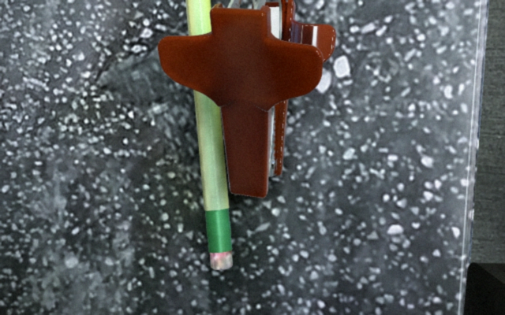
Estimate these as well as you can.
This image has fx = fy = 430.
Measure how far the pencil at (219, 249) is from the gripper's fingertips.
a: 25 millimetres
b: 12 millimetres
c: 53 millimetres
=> c
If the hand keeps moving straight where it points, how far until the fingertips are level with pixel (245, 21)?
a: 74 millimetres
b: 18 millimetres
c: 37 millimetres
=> b
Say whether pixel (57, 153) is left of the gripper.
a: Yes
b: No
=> a
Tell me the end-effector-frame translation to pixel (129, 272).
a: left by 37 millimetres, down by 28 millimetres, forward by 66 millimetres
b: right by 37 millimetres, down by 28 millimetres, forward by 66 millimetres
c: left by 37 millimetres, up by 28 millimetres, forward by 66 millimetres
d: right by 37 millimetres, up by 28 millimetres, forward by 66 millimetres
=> a
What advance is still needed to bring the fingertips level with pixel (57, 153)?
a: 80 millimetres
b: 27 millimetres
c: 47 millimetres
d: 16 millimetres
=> a
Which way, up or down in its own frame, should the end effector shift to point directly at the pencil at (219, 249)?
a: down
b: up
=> a
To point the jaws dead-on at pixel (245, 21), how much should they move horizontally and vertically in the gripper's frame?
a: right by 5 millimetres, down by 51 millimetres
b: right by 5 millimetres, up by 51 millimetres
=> b
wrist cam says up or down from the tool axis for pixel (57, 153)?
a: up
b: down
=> a
